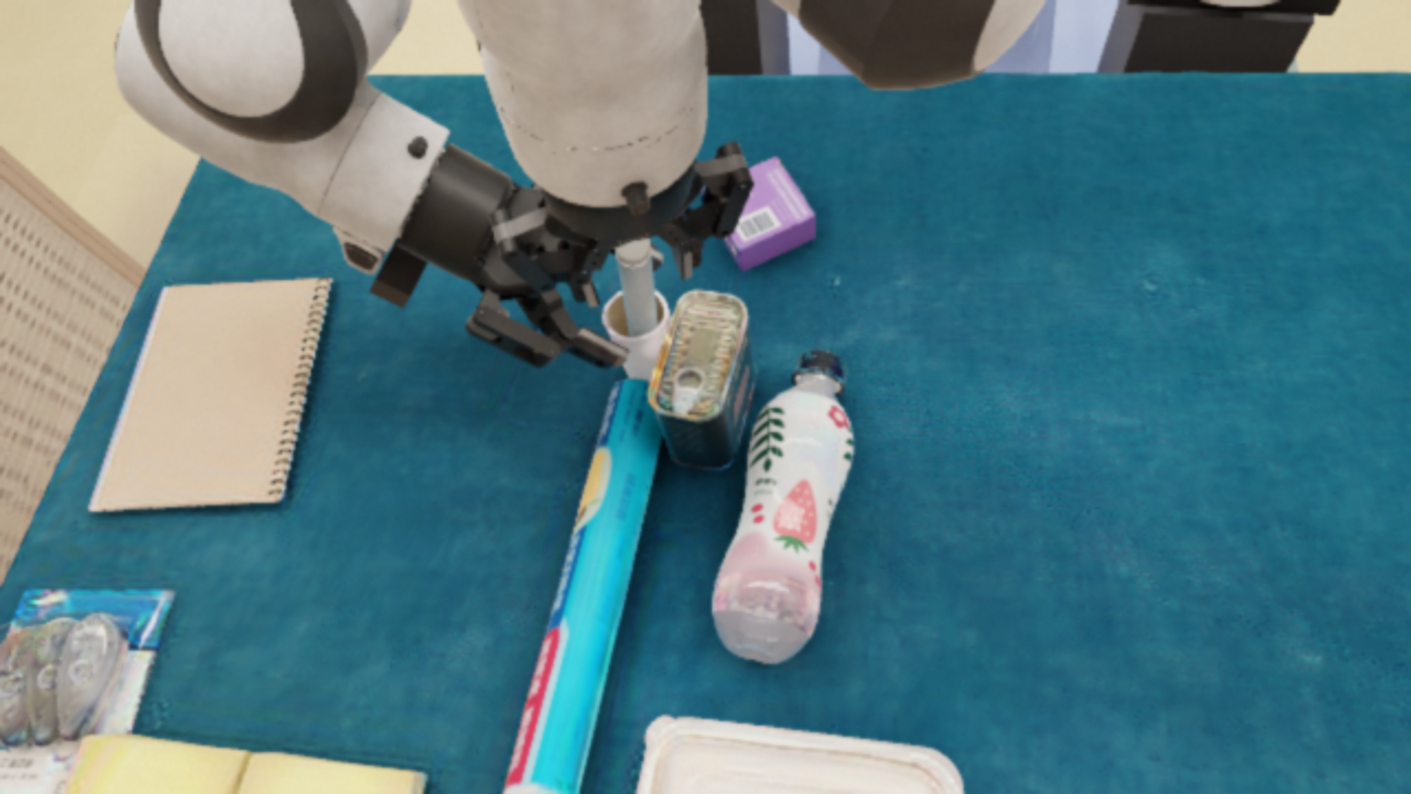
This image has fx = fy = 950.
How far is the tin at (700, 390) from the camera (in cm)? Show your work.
True size ≈ 13.0 cm
Edge pixels: (682, 465), (725, 293)
Apparent size = √((725 − 682)² + (465 − 293)²) = 177 px
Distance = focal length × true size ÷ apparent size = 950 × 13.0 ÷ 177 = 69.8 cm
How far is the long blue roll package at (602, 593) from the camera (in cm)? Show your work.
True size ≈ 4.5 cm
Edge pixels: (560, 582), (626, 599)
Apparent size = √((626 − 560)² + (599 − 582)²) = 68 px
Distance = focal length × true size ÷ apparent size = 950 × 4.5 ÷ 68 = 62.9 cm
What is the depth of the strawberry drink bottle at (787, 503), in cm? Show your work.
True size ≈ 20.0 cm
Edge pixels: (753, 659), (816, 372)
Apparent size = √((816 − 753)² + (659 − 372)²) = 294 px
Distance = focal length × true size ÷ apparent size = 950 × 20.0 ÷ 294 = 64.6 cm
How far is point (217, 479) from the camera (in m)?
0.734
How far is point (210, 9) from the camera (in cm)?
41.9
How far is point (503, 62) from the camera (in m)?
0.323
